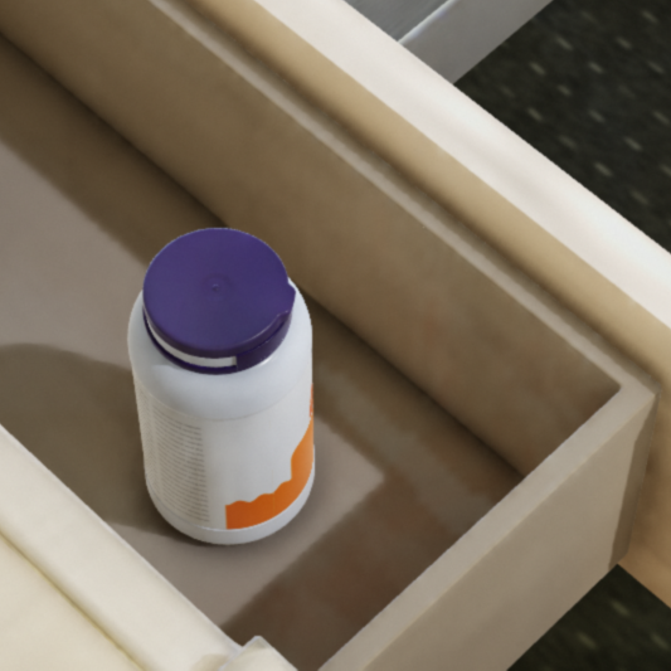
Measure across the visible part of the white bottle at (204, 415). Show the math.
True size ≈ 4.8 cm
Opposite edges: (139, 421), (311, 407)
Size in the image = √((311 - 139)² + (421 - 407)²) = 173 px
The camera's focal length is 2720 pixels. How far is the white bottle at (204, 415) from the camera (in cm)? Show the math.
Depth = focal length · true size / size in the image = 2720 · 4.8 / 173 = 75.5 cm
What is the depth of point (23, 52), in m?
0.894
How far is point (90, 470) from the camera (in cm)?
81.1
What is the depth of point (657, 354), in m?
0.724
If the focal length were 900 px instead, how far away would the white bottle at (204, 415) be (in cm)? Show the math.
Depth = focal length · true size / size in the image = 900 · 4.8 / 173 = 25.0 cm
